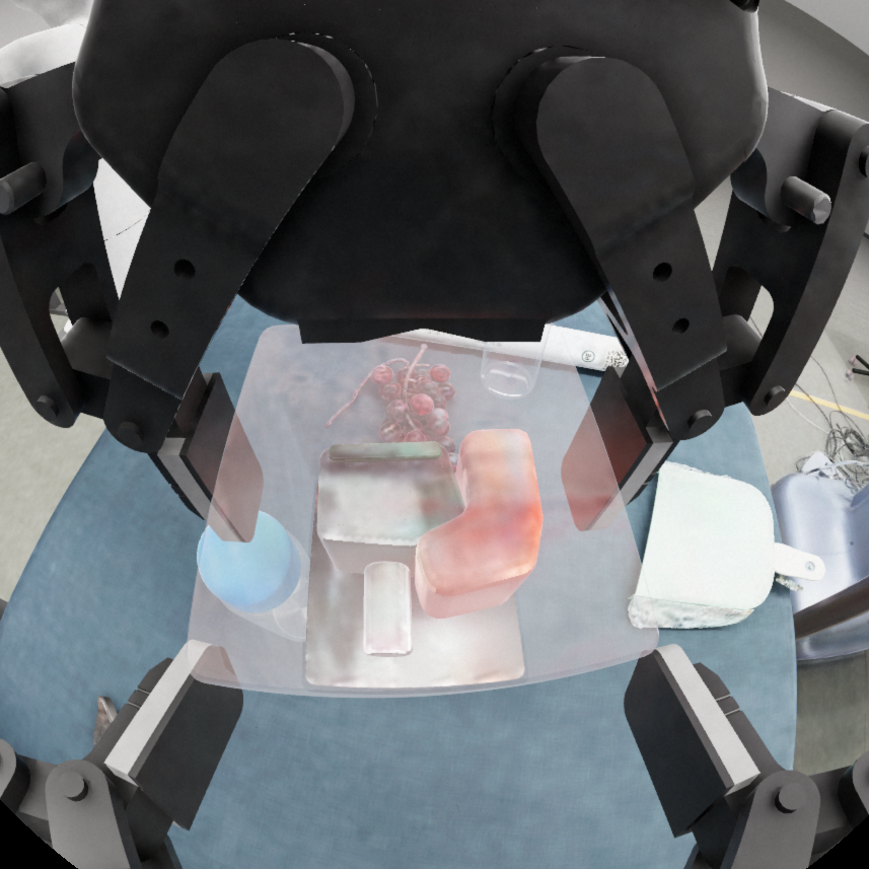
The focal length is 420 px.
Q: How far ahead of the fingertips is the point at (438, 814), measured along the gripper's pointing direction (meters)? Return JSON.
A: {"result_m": 0.055}
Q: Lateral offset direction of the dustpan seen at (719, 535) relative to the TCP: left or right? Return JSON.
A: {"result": "right"}
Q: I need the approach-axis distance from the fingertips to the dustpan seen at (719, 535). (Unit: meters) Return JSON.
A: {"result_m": 0.193}
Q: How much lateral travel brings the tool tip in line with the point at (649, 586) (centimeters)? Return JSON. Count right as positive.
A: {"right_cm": 16.1}
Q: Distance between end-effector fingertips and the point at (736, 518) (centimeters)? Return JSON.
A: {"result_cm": 33.8}
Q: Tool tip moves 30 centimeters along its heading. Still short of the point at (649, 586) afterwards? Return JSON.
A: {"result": false}
